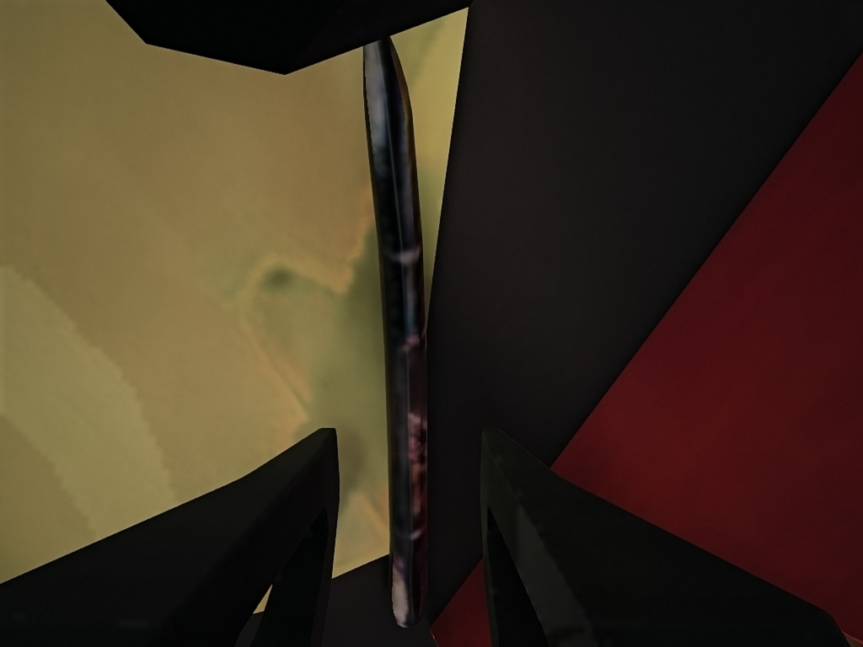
[INFO] left/right shift for the surface at column 799, row 91: right by 7.1 cm
[INFO] left/right shift for the surface at column 165, row 175: left by 4.2 cm
[INFO] left/right shift for the surface at column 363, row 279: left by 0.9 cm
[INFO] gripper advance to level with the surface at column 165, row 175: 1.8 cm
[INFO] forward reach from the gripper tips to the thin dark strip located at column 403, row 349: 1.7 cm
[INFO] Hand cam up/down from the gripper's centerline for the thin dark strip located at column 403, row 349: up
